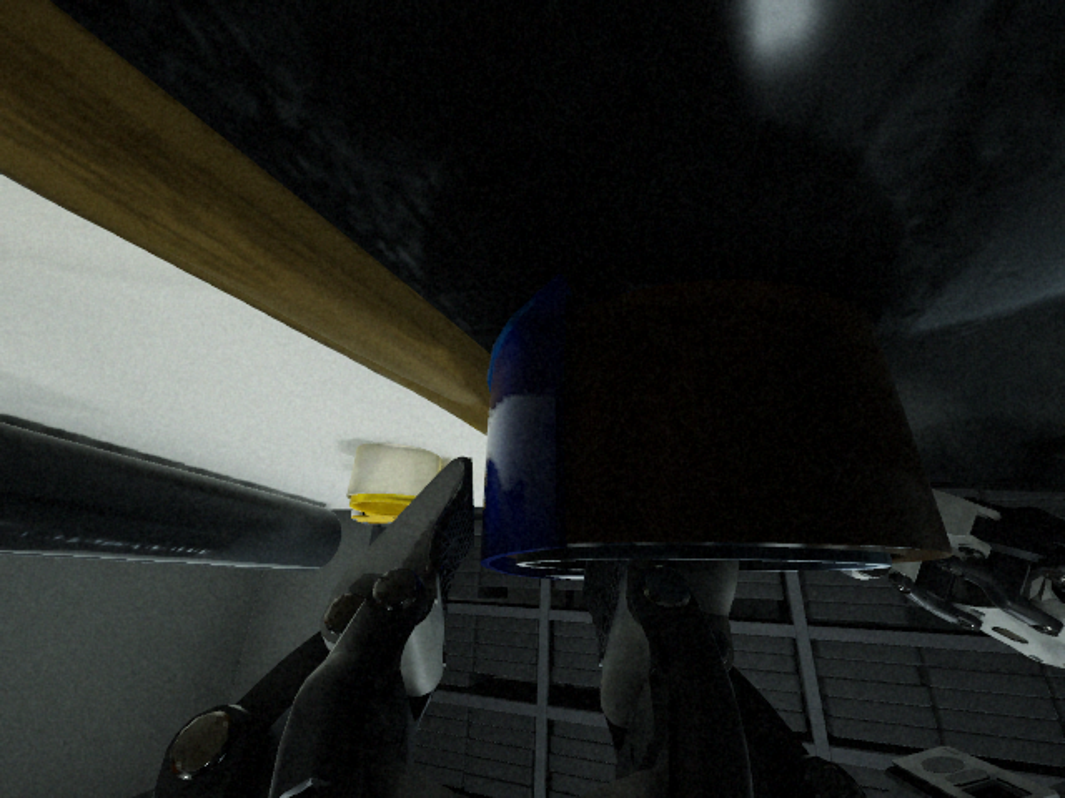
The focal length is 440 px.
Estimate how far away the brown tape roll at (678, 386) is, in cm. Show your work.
Real size ≈ 4.8 cm
Edge pixels: (729, 279), (729, 560)
Apparent size = 560 - 279 = 281 px
Distance from the camera = focal length * real size / apparent size = 440 * 4.8 / 281 = 7.5 cm
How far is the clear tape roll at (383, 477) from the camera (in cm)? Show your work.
Real size ≈ 4.4 cm
Edge pixels: (392, 444), (395, 493)
Apparent size = sqrt((395 - 392)^2 + (493 - 444)^2) = 49 px
Distance from the camera = focal length * real size / apparent size = 440 * 4.4 / 49 = 39.5 cm
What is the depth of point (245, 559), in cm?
59.1
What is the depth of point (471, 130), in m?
0.068
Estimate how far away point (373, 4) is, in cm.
5.4
